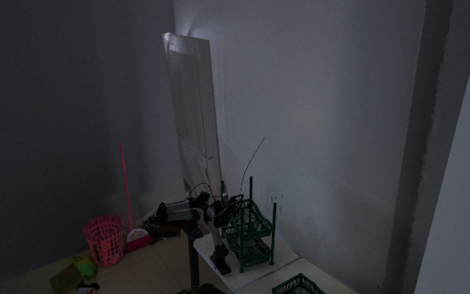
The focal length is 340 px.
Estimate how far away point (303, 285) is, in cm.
209.3
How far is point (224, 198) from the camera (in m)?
2.020
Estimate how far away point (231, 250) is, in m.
2.360
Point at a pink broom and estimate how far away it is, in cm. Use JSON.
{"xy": [134, 241], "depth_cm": 344.7}
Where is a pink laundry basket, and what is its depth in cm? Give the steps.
Location: (106, 243)
Edges: (102, 216), (102, 266)
Apparent size = 266 - 216 = 50 px
Actual size ≈ 47.2 cm
Distance = focal length · actual size / apparent size = 340 · 47.2 / 50 = 321.0 cm
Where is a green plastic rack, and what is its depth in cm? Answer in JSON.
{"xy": [267, 232], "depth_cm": 225.4}
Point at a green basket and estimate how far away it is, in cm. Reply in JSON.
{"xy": [300, 276], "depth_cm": 210.4}
